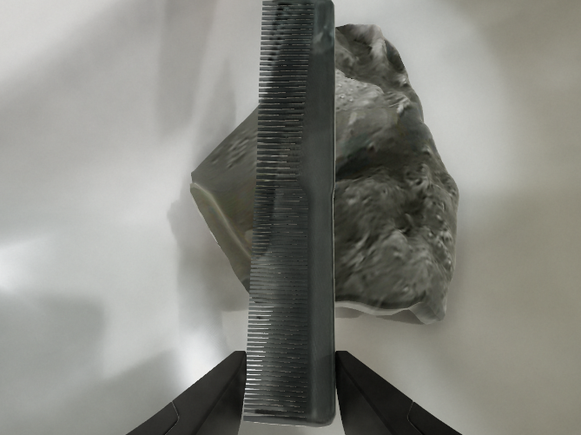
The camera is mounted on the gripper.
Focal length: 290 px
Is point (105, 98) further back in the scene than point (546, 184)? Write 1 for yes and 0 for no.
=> 0
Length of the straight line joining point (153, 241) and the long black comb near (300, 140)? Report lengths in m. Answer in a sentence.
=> They're about 0.119 meters apart.
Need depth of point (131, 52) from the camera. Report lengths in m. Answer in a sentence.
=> It's roughly 0.117 meters from the lens.
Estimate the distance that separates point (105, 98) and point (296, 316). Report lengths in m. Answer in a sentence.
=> It's about 0.121 meters.
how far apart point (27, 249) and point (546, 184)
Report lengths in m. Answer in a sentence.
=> They're about 0.282 meters apart.
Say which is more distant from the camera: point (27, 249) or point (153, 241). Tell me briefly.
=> Point (153, 241).
